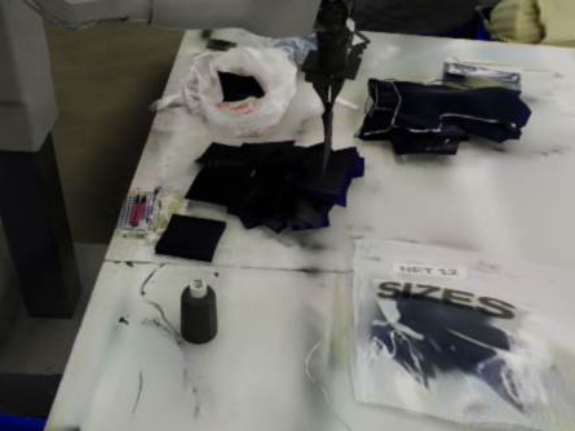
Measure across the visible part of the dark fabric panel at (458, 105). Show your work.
True span ≈ 33.3 cm
Endpoints: (398, 104), (528, 107)
Span in pixels = sqrt((528 - 398)^2 + (107 - 104)^2) = 130 px
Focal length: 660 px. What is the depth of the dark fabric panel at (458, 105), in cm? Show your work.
Distance from the camera = focal length * true span / span in pixels = 660 * 33.3 / 130 = 169.1 cm
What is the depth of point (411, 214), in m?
1.403
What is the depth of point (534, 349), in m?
1.085
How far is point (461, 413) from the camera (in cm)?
100.2
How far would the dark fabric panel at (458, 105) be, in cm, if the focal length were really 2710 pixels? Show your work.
Distance from the camera = focal length * true span / span in pixels = 2710 * 33.3 / 130 = 694.2 cm
